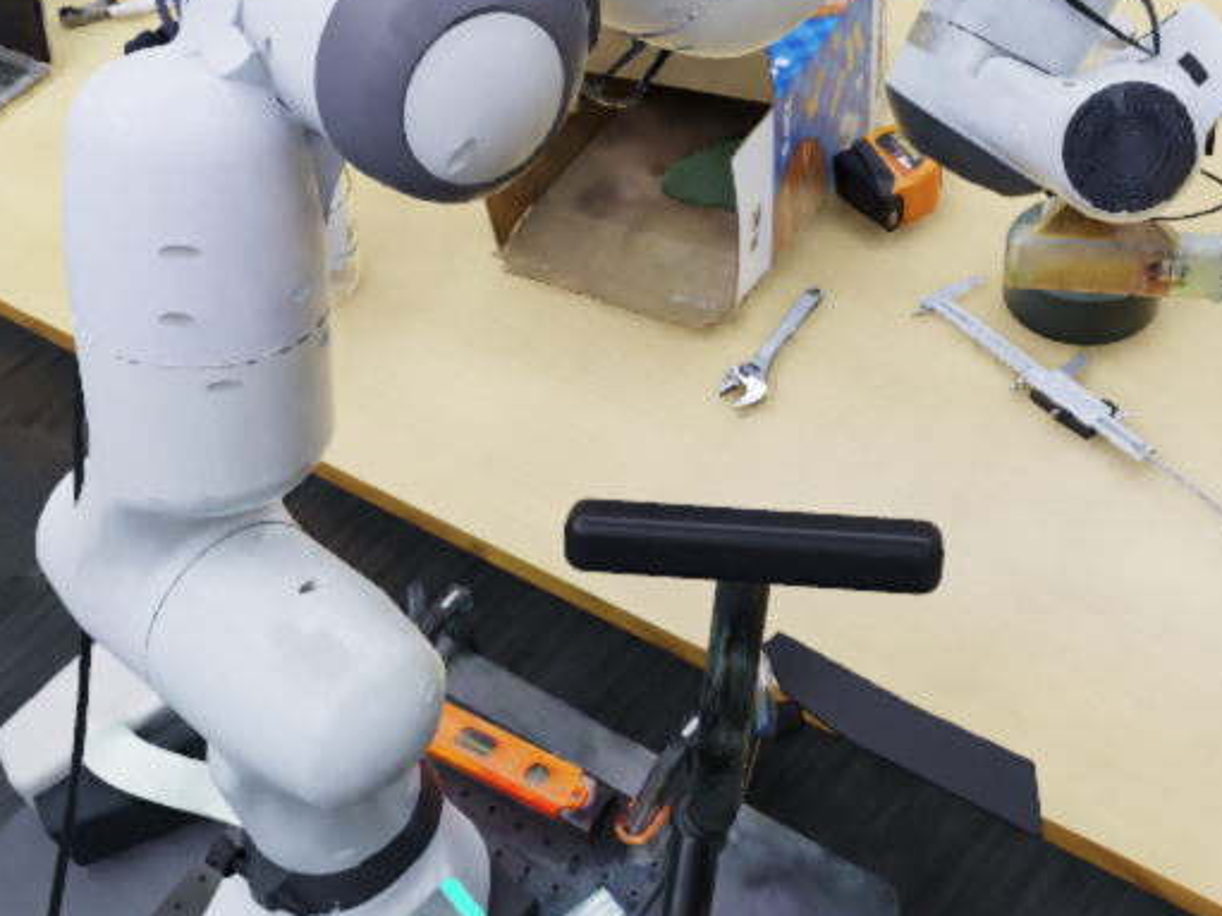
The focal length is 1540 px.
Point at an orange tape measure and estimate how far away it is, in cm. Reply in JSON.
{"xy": [897, 178], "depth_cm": 129.4}
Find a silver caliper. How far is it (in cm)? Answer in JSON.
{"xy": [1079, 412], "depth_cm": 115.6}
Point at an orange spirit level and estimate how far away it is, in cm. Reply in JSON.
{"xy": [553, 785], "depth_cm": 110.8}
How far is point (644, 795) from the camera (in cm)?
110.1
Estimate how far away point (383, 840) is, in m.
0.912
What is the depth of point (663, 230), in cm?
134.3
